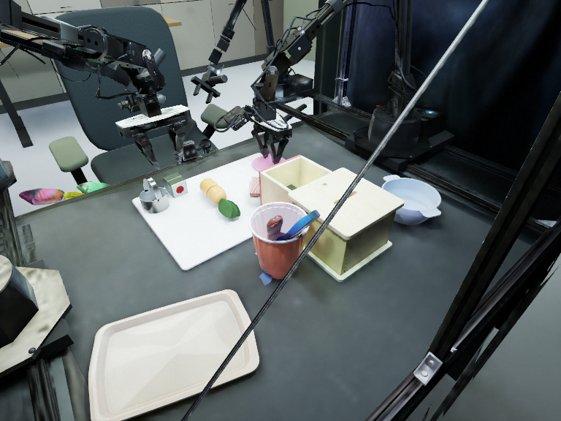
| farthest of the orange toy carrot seen at [229, 205] and the blue utensil seen at [293, 232] | The orange toy carrot. |
| depth at the metal container seen at [145, 195] | 75.2 cm. |
| Euclidean distance the blue utensil seen at [293, 232] to the spot at [245, 227] | 21.2 cm. |
